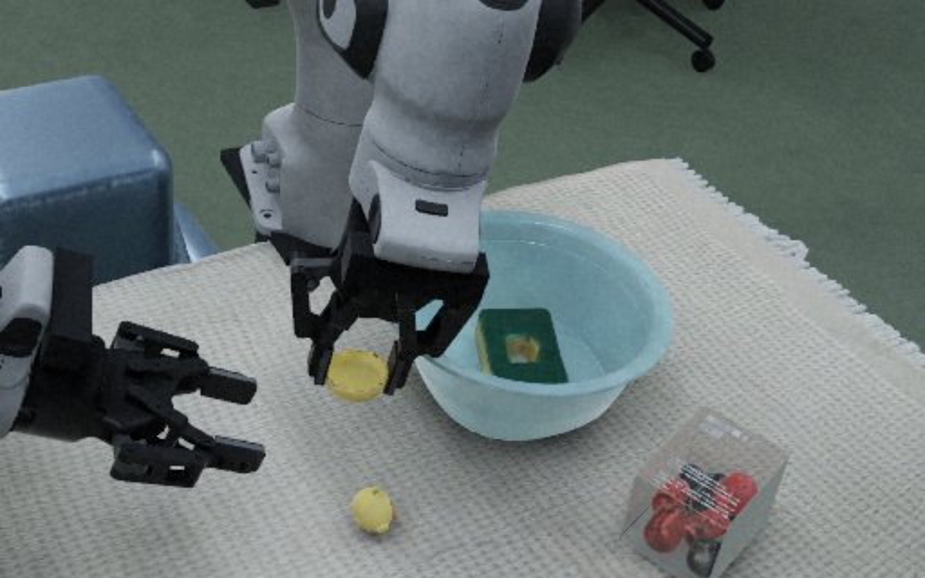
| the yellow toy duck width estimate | 3.4 cm |
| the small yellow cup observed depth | 103.0 cm |
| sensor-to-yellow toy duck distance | 106.6 cm |
